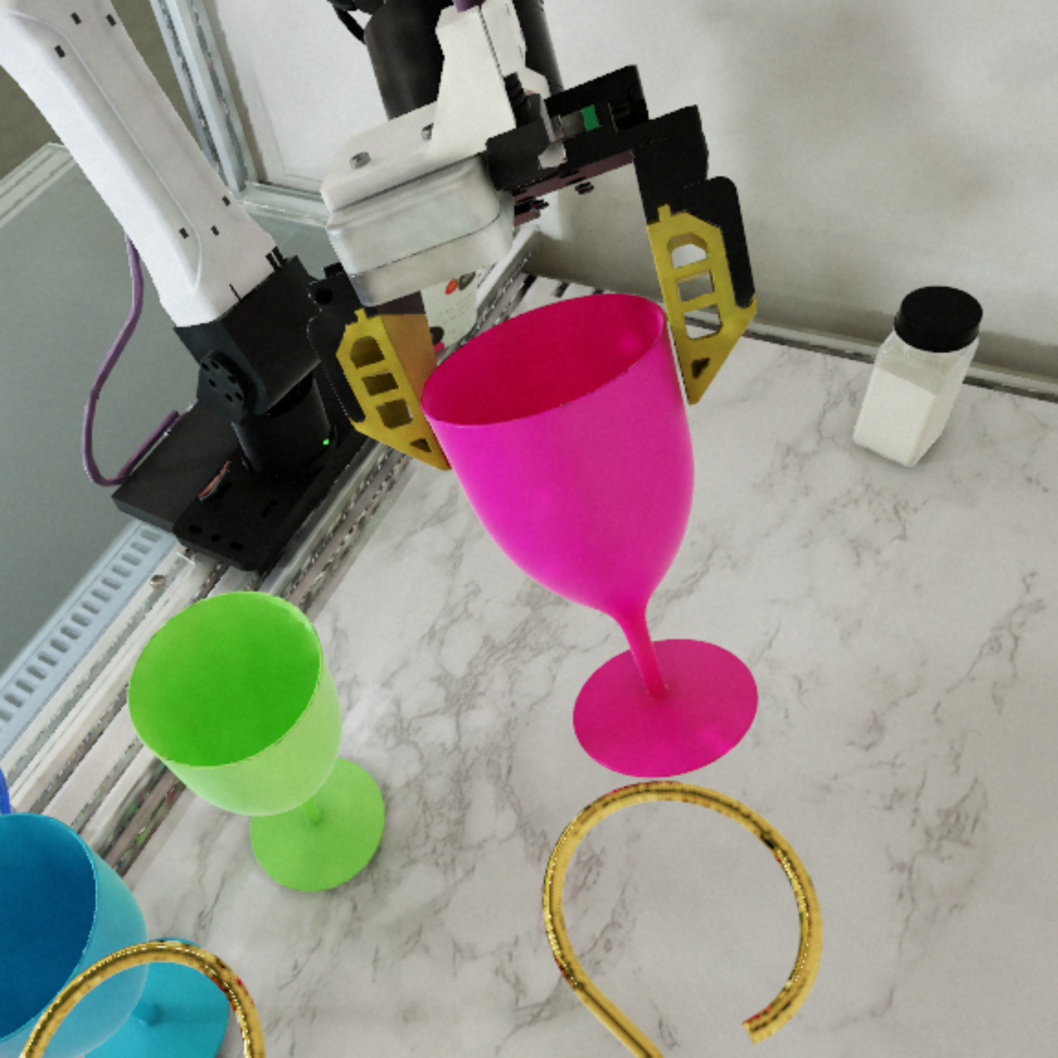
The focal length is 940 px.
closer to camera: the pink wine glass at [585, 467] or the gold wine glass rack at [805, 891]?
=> The gold wine glass rack.
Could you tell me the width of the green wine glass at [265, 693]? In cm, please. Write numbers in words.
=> Seven centimetres.
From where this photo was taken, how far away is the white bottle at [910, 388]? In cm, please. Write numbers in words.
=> Fifty-six centimetres.
